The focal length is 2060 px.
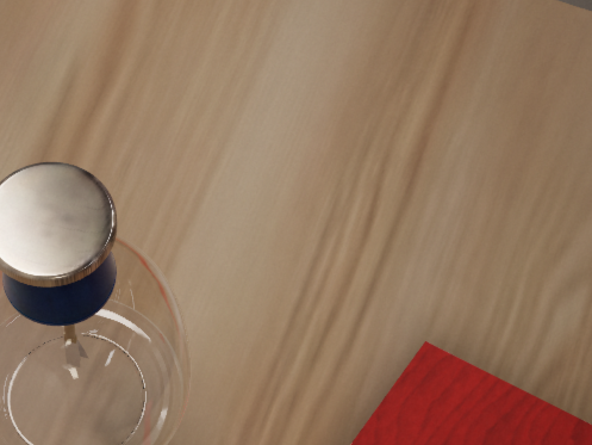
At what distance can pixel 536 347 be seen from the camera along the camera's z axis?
0.875m

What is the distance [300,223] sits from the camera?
898 millimetres

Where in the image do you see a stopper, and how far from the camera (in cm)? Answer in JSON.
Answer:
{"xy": [58, 227], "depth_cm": 71.5}

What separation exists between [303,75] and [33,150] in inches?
4.97

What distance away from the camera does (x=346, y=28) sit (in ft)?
3.108

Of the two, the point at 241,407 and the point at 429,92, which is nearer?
the point at 241,407

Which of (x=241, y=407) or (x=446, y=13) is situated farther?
(x=446, y=13)

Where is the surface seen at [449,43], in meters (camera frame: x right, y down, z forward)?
(0.070, -0.082, 0.946)

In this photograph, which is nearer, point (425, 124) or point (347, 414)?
point (347, 414)

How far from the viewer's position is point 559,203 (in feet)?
2.982

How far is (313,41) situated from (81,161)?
0.122 m

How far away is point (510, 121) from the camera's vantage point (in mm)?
928

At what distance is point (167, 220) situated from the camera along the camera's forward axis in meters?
0.896

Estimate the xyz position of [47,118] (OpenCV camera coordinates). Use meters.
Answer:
(-0.111, -0.046, 0.917)

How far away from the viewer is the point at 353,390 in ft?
2.828

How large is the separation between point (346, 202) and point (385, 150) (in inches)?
1.26

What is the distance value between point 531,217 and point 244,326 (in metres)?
0.137

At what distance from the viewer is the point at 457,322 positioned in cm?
87.9
